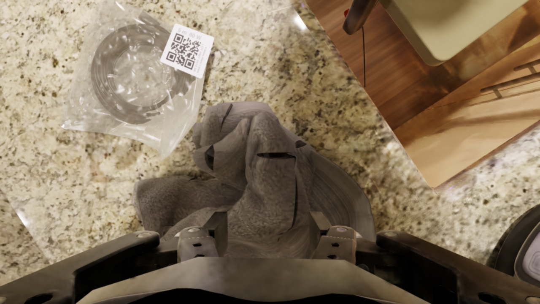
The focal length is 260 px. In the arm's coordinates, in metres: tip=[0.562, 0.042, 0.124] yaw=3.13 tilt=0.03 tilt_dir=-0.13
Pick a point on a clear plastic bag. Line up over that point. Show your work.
Clear plastic bag: at (148, 61)
Where the gripper would land: (270, 204)
Offset right in the picture ≈ -0.155 m
Offset up in the picture ≈ 0.157 m
Picture right, in the arm's axes = (cos(yaw), sin(yaw)) = (cos(3.13), sin(3.13)) = (-1.000, 0.012)
Picture up, in the arm's axes = (-sin(yaw), cos(yaw)) = (-0.012, -1.000)
Move = offset right · picture right + offset up · picture up = -0.155 · (-1.000, 0.012) + 0.157 · (-0.012, -1.000) = (0.153, -0.159) m
Target = tip + move = (0.562, 0.042) + (0.153, -0.159) = (0.715, -0.117) m
Length of the move = √(0.153² + (-0.159)²) = 0.221 m
Already lined up (within 0.02 m)? 0.221 ≥ 0.02, so no
